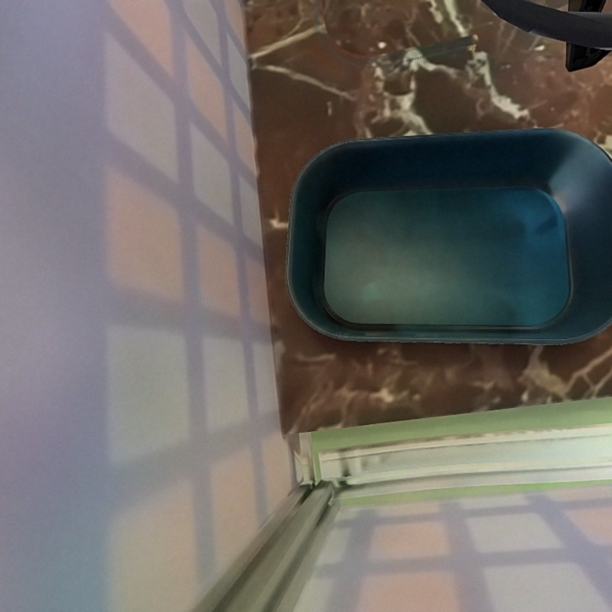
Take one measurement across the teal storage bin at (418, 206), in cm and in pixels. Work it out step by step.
True size ≈ 16.4 cm
Opposite edges: (459, 132), (459, 342)
Size in pixels = 342 - 132 = 210 px
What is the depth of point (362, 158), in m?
0.297
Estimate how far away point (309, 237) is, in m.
0.306
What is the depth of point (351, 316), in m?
0.310
